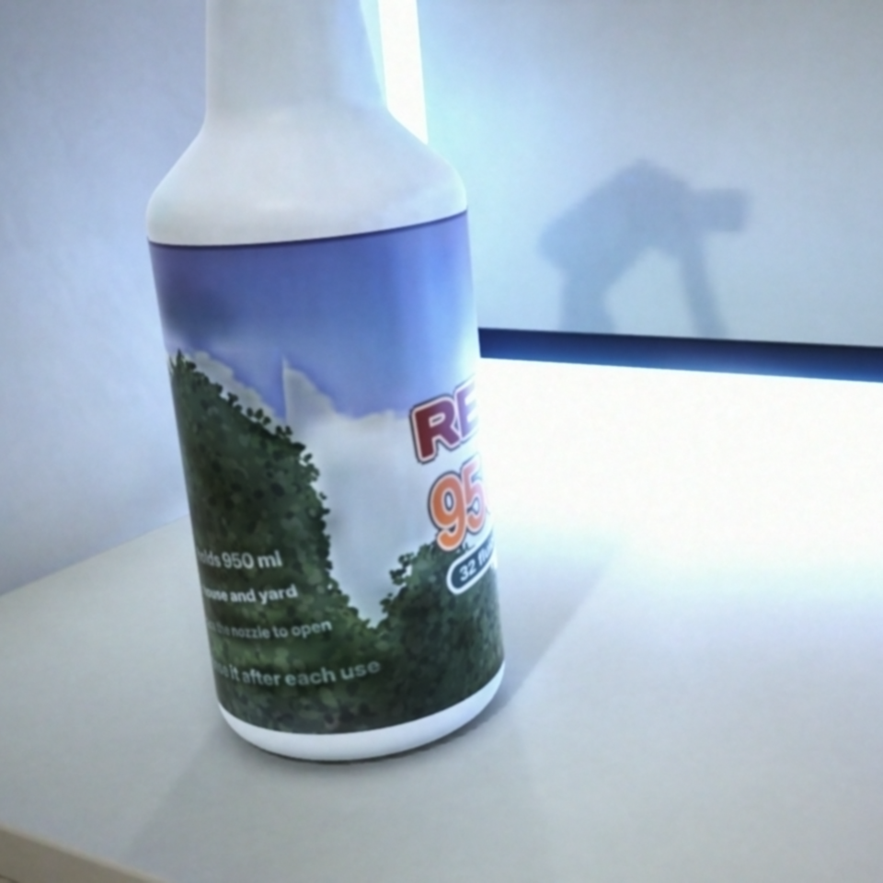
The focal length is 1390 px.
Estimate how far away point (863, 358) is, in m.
0.605
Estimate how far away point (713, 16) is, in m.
0.608
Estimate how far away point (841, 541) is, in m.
0.520
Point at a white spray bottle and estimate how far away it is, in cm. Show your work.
Pixel: (331, 232)
Edge pixels: (171, 388), (480, 363)
Size in the image = sqrt((480 - 171)^2 + (388 - 363)^2) = 310 px
Real size: about 8.2 cm
Distance from the camera = focal length * real size / size in the image = 1390 * 8.2 / 310 = 36.8 cm
